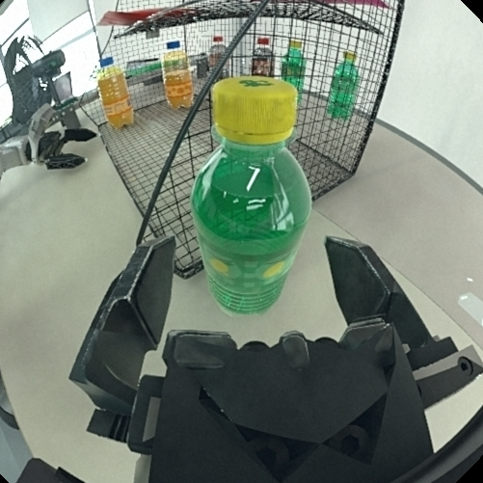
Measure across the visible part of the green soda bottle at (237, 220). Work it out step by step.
True size ≈ 4.9 cm
Edges: (192, 218), (306, 224)
Size in pixels = √((306 − 192)² + (224 − 218)²) = 114 px
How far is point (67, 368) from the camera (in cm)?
14.2
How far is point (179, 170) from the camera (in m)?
0.302
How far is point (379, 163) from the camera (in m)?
0.319
